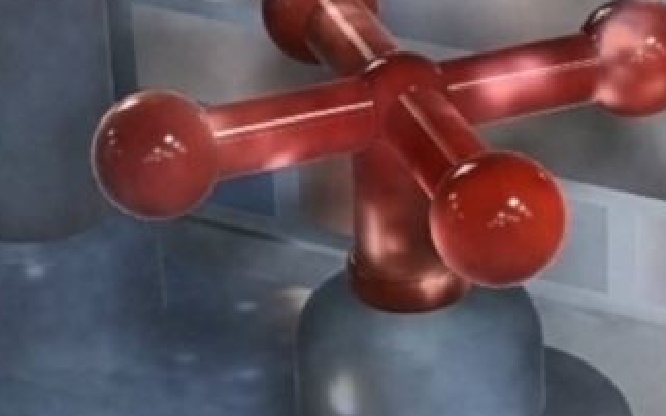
[request] Would you say the red tap handle located at <151, 157> lies more than 6 inches from where the camera is? True or false?
[reply] true
[request] Would you say point <382, 235> lies more than 5 inches from where the camera is? True or false?
[reply] true
[request] Would you say point <405, 268> lies more than 5 inches from where the camera is? True or false?
[reply] true
[request] Would you say point <485, 110> lies more than 7 inches from where the camera is? True or false?
[reply] true
[request] Would you say point <611, 87> lies more than 20 inches from where the camera is? True or false?
[reply] false
